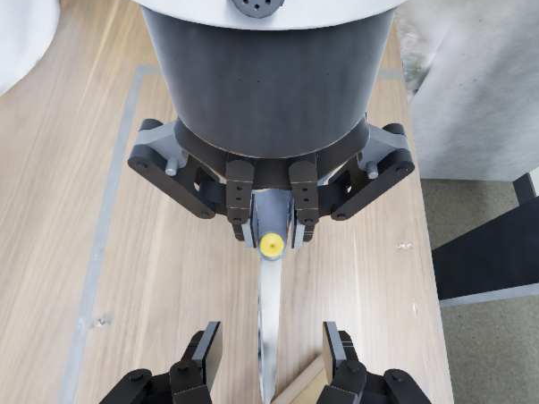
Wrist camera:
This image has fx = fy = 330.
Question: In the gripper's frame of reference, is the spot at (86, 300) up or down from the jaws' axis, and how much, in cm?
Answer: Move the gripper 9.4 cm down.

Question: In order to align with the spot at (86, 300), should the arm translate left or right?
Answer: Hmm, left.

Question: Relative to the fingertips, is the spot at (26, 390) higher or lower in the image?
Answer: The spot at (26, 390) is lower in the image.

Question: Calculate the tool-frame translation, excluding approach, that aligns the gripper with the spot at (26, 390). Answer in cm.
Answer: You'd move 30.7 cm left and 18.2 cm down.

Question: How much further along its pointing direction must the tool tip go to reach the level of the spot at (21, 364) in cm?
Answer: Roughly 20.1 cm ahead of the tips.

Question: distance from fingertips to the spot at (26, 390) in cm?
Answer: Close to 40.3 cm.

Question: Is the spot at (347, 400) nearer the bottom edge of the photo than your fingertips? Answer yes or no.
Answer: Yes.

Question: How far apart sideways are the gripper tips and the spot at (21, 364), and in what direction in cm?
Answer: That's 32.1 cm left.

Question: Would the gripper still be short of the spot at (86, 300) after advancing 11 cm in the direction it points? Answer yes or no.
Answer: Yes

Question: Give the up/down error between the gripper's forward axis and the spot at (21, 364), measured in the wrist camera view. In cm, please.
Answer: 15.8 cm down relative to the gripper axis.

